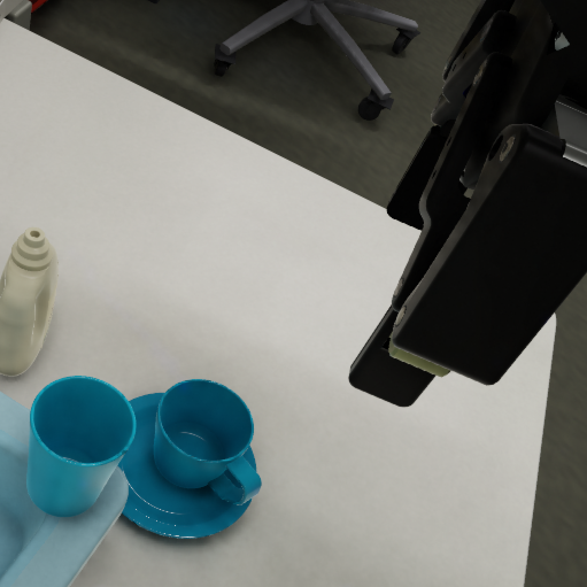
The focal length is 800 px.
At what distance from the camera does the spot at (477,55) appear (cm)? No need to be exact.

24 centimetres

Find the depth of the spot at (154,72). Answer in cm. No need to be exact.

188 centimetres

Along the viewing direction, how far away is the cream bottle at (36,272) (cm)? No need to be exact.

43 centimetres

